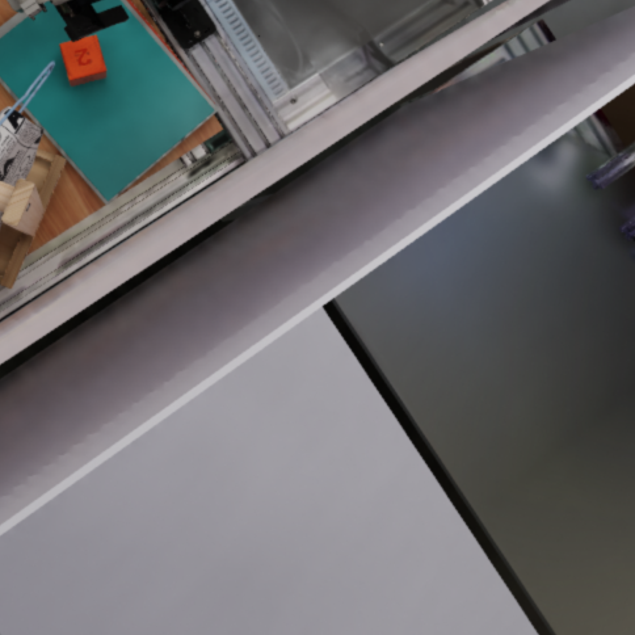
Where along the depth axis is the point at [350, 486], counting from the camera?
around 156 cm
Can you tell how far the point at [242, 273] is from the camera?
around 87 cm
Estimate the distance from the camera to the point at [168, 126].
around 140 cm
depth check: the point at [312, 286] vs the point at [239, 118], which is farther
the point at [239, 118]
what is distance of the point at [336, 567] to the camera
around 156 cm
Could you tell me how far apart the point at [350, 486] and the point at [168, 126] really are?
around 68 cm
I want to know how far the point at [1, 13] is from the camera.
around 133 cm
